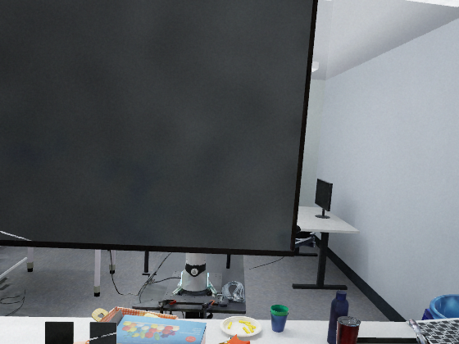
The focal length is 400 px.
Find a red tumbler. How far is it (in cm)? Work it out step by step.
Location: (346, 333)
Endpoints: (336, 339), (356, 342)
Size in the image = √((356 − 336)² + (342 − 339)²) = 20 px
Physical size ≈ 7.7 cm
Depth = focal length × physical size ÷ size in the image = 400 × 7.7 ÷ 20 = 154.0 cm
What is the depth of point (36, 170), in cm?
97.8
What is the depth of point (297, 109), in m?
1.038
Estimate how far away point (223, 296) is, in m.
2.206
